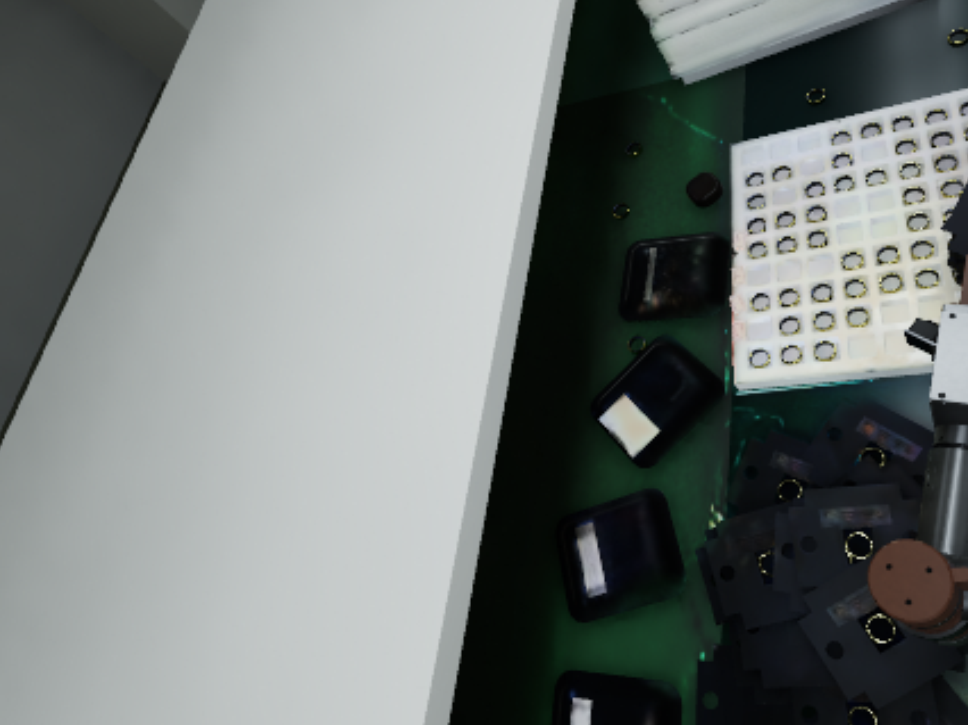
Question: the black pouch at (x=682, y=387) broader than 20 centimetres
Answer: no

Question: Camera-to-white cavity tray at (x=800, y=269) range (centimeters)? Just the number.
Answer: 88.0

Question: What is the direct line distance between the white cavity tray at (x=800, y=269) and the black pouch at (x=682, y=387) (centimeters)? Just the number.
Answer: 19.3

